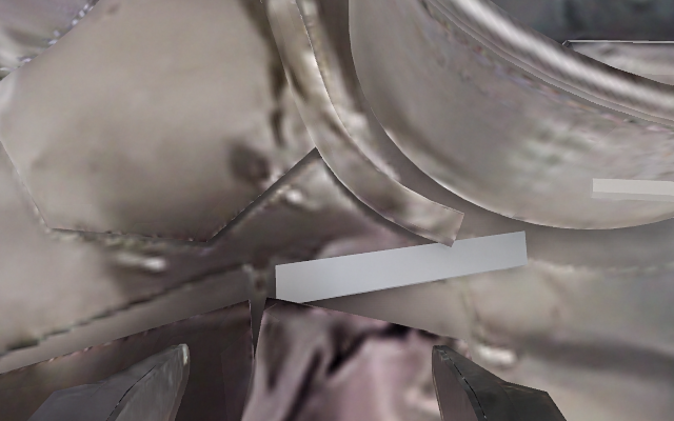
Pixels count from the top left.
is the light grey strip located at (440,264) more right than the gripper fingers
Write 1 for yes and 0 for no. 1
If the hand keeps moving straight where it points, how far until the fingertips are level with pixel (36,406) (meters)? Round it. 0.04 m
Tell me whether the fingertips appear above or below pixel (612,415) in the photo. Above
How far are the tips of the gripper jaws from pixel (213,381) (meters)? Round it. 0.06 m
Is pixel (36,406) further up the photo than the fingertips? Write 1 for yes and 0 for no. 0
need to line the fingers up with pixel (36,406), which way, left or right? Left
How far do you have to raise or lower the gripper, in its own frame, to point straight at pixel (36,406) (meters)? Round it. Down by 0.03 m
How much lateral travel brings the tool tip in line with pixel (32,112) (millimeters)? Left by 93 mm
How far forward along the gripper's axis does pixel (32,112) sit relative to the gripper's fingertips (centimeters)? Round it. 8 cm
